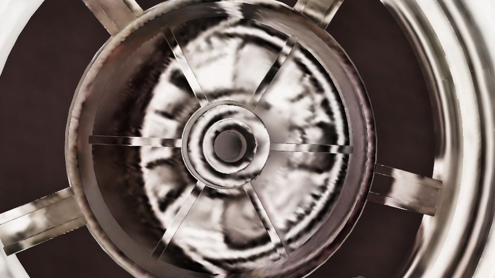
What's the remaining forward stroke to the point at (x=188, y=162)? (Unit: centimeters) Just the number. 10.2
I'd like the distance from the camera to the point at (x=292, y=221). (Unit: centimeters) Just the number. 27.6
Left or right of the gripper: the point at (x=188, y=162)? left
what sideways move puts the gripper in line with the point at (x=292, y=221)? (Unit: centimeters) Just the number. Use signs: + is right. 1.7
